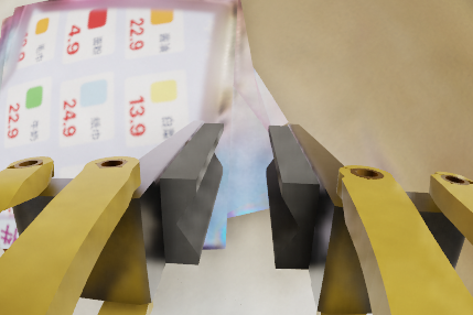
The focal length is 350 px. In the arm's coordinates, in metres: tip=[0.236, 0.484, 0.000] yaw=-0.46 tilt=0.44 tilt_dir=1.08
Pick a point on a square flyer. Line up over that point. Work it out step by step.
Square flyer: at (254, 145)
Spot straight below the gripper: (244, 161)
Gap right in the image: about 0.004 m
Gap up in the image: about 0.007 m
Image right, in the arm's axes = (cos(yaw), sin(yaw)) = (cos(-0.46), sin(-0.46)) = (0.896, -0.444)
Image up, in the arm's axes = (-sin(yaw), cos(yaw)) = (0.444, 0.896)
Move = gap right * image right + gap up * image up = 0.004 * (0.896, -0.444) + 0.007 * (0.444, 0.896) = (0.007, 0.004) m
Goal = tip + move = (0.236, 0.484) + (0.007, 0.004) = (0.243, 0.488) m
Distance to move = sqrt(0.007^2 + 0.004^2) = 0.008 m
Lined up already (within 0.02 m)? 0.008 < 0.02, so yes
